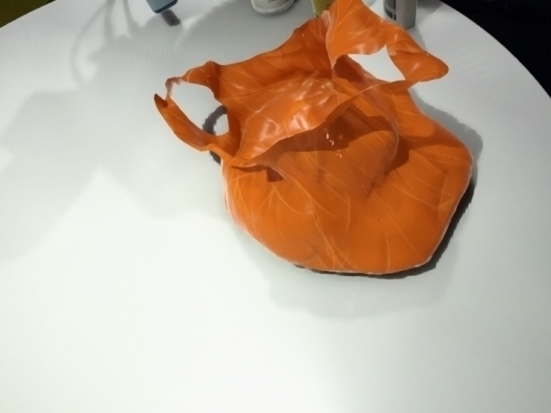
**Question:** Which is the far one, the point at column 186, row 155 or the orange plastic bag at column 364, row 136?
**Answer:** The point at column 186, row 155

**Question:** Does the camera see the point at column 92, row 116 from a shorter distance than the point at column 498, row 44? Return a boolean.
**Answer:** False

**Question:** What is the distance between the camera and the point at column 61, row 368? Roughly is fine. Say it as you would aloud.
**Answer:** Fifteen inches

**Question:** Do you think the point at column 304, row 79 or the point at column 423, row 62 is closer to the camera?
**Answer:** The point at column 423, row 62

